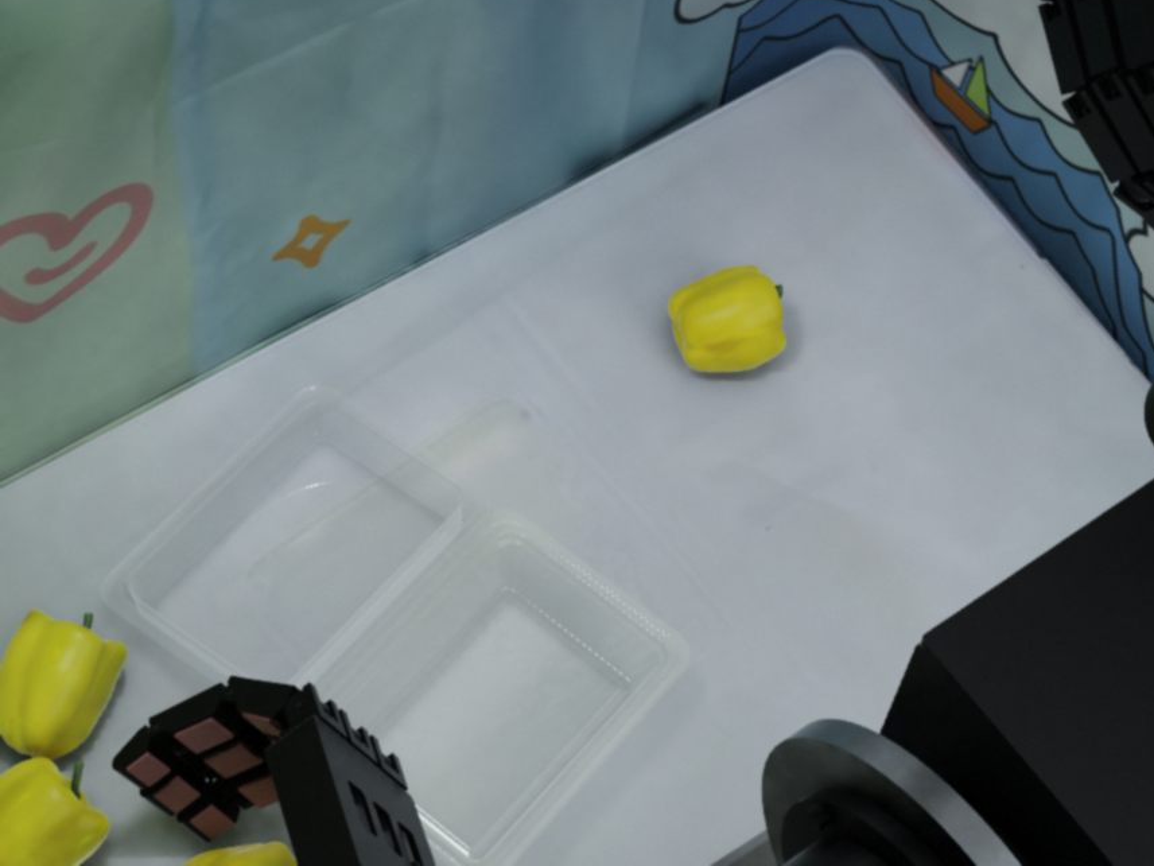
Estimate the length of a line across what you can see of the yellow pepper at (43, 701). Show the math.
Physical size ≈ 10.1 cm
Edges: (18, 752), (88, 612)
Size in pixels = sqrt((88 - 18)^2 + (752 - 612)^2) = 157 px
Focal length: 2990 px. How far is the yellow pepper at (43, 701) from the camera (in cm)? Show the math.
Depth = focal length * physical size / size in pixels = 2990 * 10.1 / 157 = 192.4 cm
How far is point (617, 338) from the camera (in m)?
2.20
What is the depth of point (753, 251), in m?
2.25
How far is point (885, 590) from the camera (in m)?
2.11
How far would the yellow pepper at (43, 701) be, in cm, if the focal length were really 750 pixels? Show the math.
Depth = focal length * physical size / size in pixels = 750 * 10.1 / 157 = 48.2 cm
